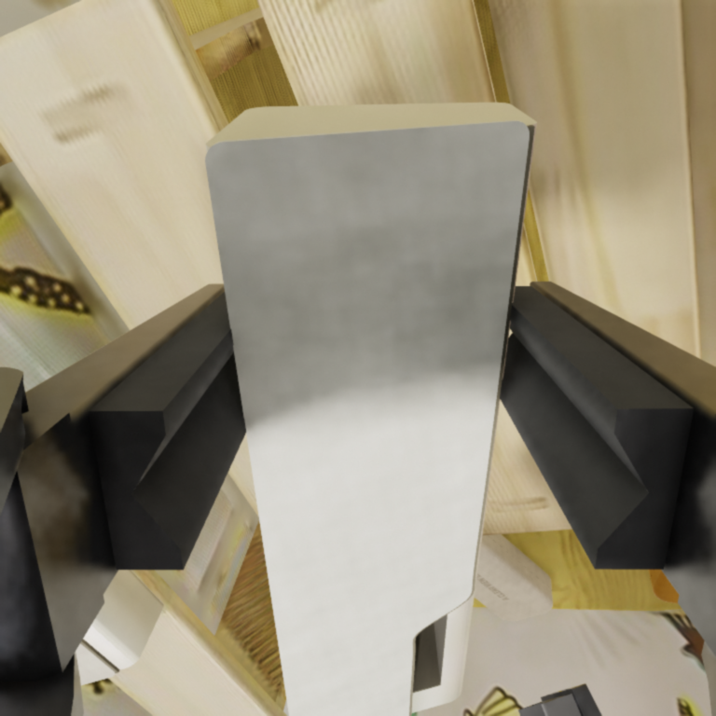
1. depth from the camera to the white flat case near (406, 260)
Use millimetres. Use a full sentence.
The estimated depth of the white flat case near (406, 260) from the camera is 89 millimetres.
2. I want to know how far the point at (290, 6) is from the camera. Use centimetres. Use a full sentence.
The camera sees the point at (290, 6) at a depth of 18.9 centimetres.
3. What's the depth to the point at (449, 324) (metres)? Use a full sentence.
In this image, the depth of the point at (449, 324) is roughly 0.097 metres.
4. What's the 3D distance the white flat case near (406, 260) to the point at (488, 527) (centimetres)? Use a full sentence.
As the crow flies, the white flat case near (406, 260) to the point at (488, 527) is 27.6 centimetres.
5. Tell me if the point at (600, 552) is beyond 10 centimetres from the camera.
No.
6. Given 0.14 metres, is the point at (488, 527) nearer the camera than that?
No.
